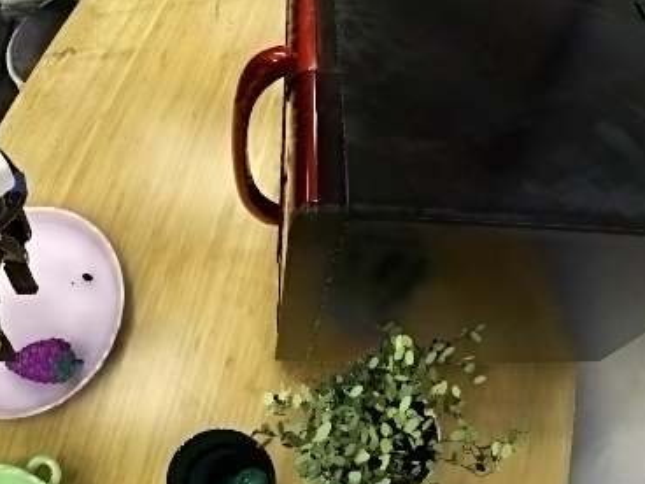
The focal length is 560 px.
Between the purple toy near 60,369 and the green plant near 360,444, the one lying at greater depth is the purple toy.
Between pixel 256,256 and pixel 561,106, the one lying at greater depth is pixel 256,256.
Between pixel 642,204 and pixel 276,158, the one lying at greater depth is pixel 276,158.
